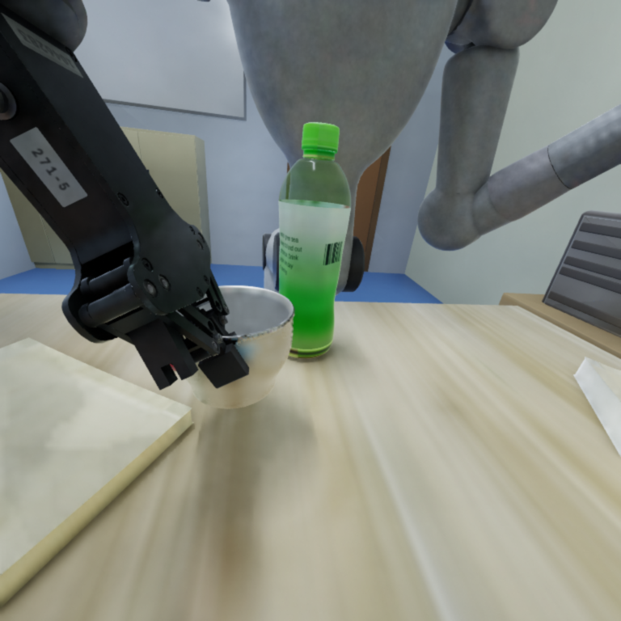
the spot at pixel x=479, y=133 camera range:
43.3 cm
further back: the green drink bottle at x=305, y=266 or the spot at pixel x=155, y=432:
the green drink bottle at x=305, y=266
estimated depth of the spot at pixel x=164, y=313:
8.9 cm
depth of the spot at pixel x=484, y=62:
38.8 cm
the spot at pixel x=54, y=86 observed depth:
8.4 cm
estimated depth of the spot at pixel x=469, y=221:
49.1 cm
estimated depth of the spot at pixel x=348, y=263:
47.1 cm
